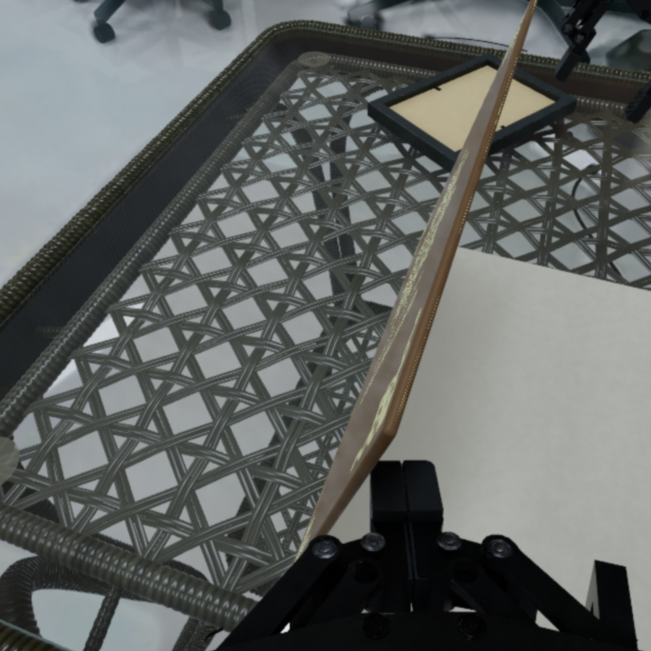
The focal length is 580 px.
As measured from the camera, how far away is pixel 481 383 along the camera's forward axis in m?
0.289

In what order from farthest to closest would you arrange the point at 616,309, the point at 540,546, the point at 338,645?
the point at 616,309
the point at 540,546
the point at 338,645

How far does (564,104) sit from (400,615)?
51.0cm

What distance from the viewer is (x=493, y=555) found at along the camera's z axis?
117mm

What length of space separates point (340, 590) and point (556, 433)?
19.3cm

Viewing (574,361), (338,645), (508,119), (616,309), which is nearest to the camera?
(338,645)

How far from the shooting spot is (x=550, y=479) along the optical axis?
0.257 metres

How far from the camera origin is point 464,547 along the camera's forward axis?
4.83 inches

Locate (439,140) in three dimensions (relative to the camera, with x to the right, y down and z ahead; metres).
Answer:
(0.098, -0.158, 0.481)

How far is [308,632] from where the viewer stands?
99mm

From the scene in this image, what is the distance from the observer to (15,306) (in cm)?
39.4

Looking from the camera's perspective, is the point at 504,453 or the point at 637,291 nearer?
the point at 504,453

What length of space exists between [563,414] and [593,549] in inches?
2.50

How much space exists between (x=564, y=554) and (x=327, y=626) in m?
0.175

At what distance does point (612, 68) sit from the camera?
563mm

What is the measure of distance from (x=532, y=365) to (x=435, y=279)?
0.594 ft

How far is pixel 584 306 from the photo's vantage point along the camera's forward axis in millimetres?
318

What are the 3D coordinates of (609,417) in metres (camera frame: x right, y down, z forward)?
(0.138, 0.045, 0.275)

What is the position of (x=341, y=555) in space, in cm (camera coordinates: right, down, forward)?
(0.3, 4.7, 11.9)

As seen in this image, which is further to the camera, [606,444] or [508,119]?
[508,119]

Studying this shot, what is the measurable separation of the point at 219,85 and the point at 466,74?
0.242 m

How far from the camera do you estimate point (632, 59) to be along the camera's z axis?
1.466m

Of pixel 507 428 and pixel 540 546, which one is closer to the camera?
pixel 540 546
